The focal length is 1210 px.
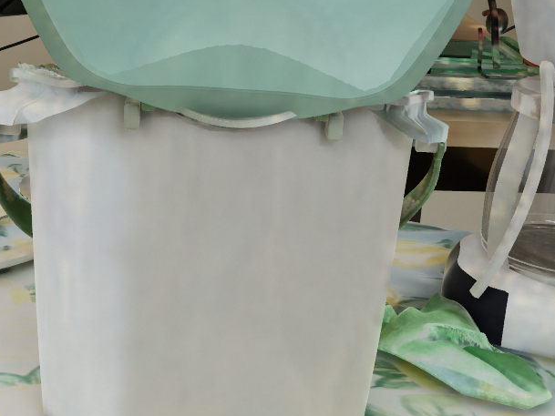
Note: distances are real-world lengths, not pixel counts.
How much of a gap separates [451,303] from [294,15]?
0.397 meters

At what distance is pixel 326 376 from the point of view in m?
0.731

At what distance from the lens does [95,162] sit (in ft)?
2.174

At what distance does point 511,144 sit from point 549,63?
0.266ft

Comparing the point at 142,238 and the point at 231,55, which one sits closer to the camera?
the point at 231,55

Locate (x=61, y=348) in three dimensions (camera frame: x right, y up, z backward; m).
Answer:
(-0.129, -0.084, -0.723)

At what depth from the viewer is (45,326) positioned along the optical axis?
73.4 centimetres

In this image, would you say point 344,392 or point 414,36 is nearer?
point 414,36

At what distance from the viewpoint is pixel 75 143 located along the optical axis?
0.663 metres

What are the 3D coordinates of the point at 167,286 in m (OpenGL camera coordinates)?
(-0.062, -0.044, -0.685)

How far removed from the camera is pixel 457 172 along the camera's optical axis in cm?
136.9

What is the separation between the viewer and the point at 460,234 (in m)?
1.183

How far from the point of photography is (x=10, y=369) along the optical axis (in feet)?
2.742

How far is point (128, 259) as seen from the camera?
683 mm

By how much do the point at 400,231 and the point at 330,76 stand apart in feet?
1.875

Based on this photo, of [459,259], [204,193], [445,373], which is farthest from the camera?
[459,259]

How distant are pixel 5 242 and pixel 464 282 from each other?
0.407 m
